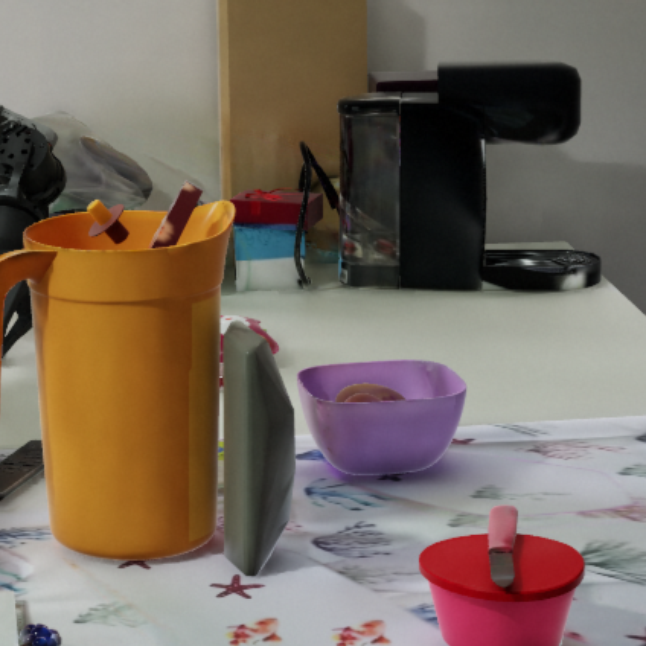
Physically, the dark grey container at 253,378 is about 0.5 feet in length.
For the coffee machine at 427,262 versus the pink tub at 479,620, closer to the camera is the pink tub.
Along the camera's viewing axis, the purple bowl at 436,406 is 5.4 feet out.
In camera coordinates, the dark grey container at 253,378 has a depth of 4.8 feet.
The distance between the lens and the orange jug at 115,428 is 4.9 feet.
